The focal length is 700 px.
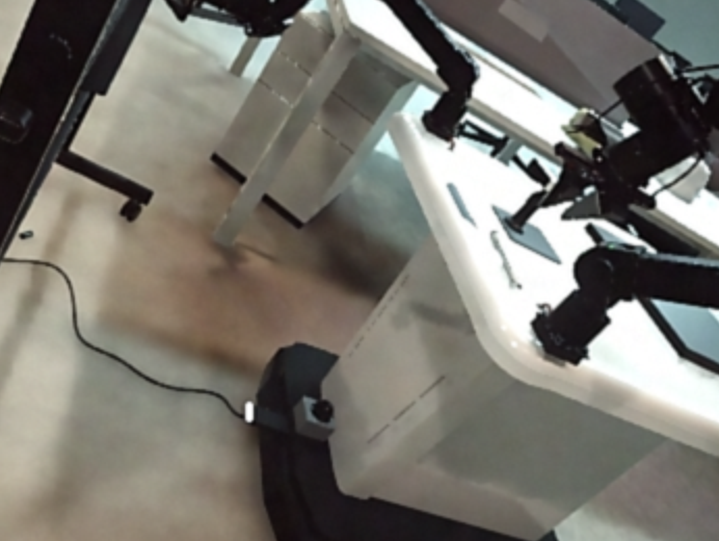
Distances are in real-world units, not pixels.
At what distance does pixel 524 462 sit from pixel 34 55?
1252mm

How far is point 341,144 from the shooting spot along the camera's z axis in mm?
2216

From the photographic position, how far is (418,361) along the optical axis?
1304 millimetres

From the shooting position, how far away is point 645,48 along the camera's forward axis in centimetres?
256.5

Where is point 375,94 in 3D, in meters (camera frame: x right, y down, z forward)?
(0.044, -0.538, 2.128)

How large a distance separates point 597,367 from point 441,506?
625mm

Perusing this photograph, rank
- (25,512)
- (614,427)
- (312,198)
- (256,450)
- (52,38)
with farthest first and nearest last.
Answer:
(312,198) > (256,450) > (614,427) > (25,512) > (52,38)

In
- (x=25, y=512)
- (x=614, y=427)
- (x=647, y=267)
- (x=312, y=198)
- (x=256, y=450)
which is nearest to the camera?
(x=647, y=267)

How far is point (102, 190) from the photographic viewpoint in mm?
1879

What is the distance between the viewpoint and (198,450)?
1.42m

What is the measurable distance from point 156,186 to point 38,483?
1.09 m

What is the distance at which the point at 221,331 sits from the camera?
5.702 feet

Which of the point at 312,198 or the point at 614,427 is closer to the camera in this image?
the point at 614,427

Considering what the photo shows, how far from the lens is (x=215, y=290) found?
184.8cm

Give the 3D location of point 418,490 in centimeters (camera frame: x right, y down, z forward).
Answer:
(11.4, 43.6, 142.5)

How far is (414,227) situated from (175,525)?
1.93 metres

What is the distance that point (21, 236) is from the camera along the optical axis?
5.111 feet

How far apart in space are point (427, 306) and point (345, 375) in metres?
0.27

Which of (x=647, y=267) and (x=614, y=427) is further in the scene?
(x=614, y=427)

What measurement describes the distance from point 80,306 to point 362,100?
1.08 meters

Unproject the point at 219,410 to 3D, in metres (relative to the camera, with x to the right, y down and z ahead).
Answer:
(-0.313, 0.310, 1.536)

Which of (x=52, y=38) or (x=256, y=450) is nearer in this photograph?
(x=52, y=38)

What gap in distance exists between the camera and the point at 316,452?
1421 mm
